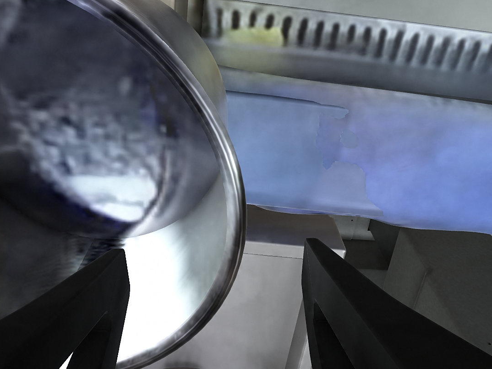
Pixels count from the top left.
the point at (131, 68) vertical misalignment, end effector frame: 2.3 centimetres up.
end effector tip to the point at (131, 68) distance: 12.3 centimetres.
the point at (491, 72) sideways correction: 19.0 centimetres to the right.
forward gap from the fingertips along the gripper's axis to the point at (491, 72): 20.2 centimetres.
